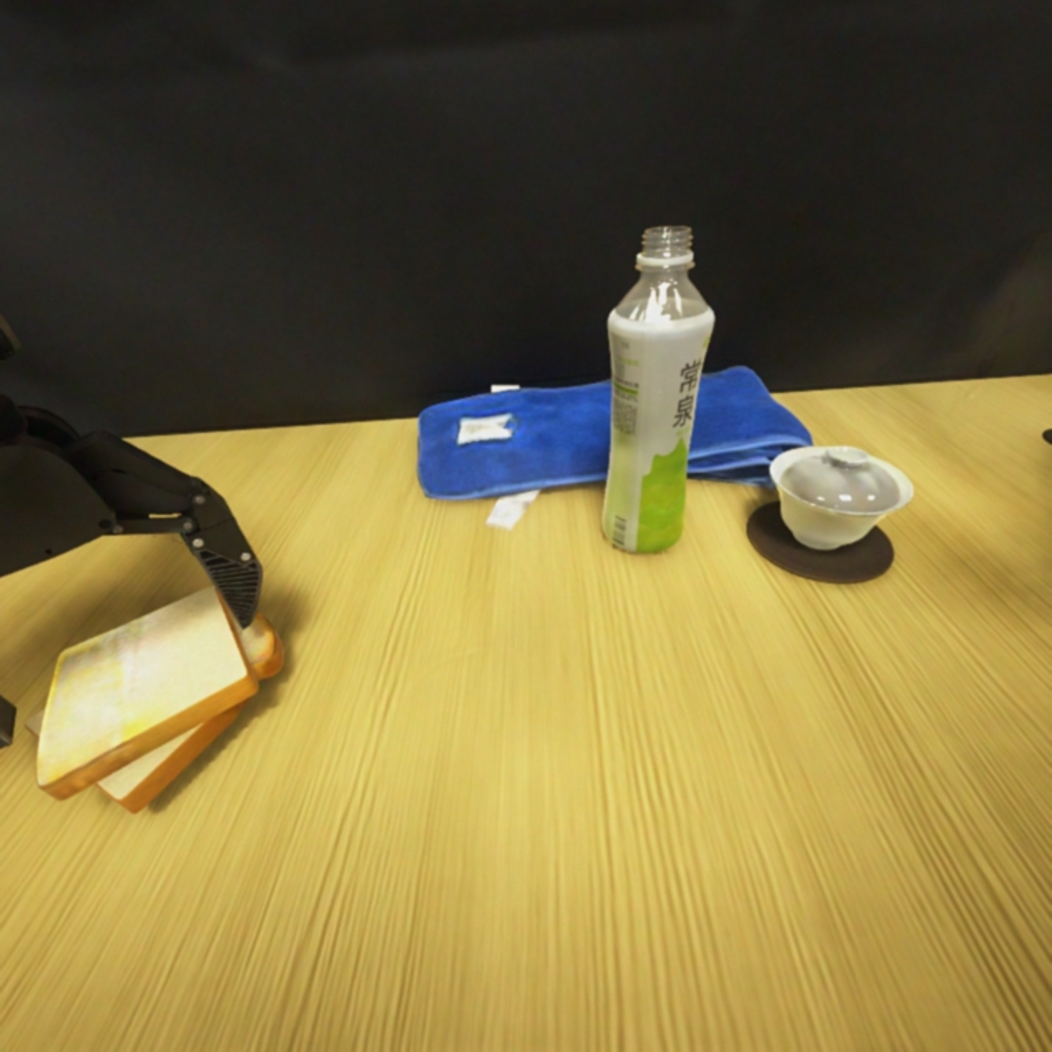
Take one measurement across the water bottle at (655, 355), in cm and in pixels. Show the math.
True size: about 21.0 cm
Opposite edges: (627, 550), (675, 226)
Size in pixels = sqrt((675 - 627)^2 + (550 - 226)^2) = 328 px
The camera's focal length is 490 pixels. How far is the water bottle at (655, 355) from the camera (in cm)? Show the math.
Distance = focal length * true size / size in pixels = 490 * 21.0 / 328 = 31.4 cm
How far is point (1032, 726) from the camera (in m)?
0.256
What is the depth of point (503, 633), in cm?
33.2
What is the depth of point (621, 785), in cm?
24.9
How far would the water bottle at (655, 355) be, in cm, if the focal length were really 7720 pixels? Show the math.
Distance = focal length * true size / size in pixels = 7720 * 21.0 / 328 = 494.3 cm
